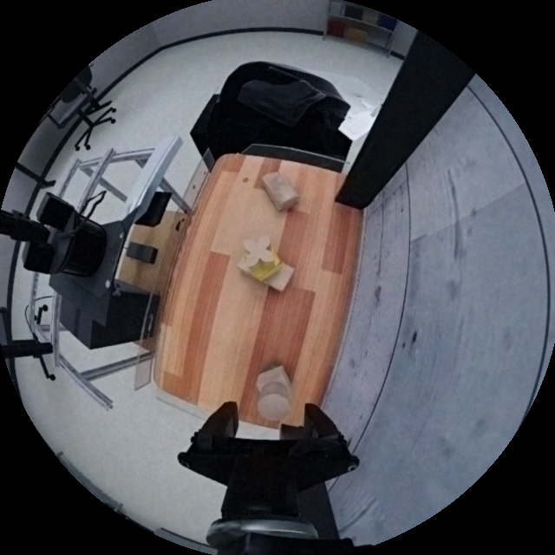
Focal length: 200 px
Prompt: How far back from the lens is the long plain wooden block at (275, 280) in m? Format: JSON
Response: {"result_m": 0.219}

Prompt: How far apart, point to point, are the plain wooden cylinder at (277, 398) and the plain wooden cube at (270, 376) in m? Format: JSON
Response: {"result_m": 0.038}

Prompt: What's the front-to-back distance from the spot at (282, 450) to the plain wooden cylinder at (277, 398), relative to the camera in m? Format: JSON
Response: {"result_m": 0.062}

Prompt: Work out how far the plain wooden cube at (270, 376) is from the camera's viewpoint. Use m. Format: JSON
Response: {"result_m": 0.182}

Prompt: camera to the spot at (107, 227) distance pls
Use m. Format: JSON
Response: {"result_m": 0.225}

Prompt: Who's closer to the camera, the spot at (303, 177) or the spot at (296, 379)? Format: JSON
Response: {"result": "spot at (296, 379)"}

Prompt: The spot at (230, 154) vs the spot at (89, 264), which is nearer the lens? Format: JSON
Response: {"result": "spot at (89, 264)"}

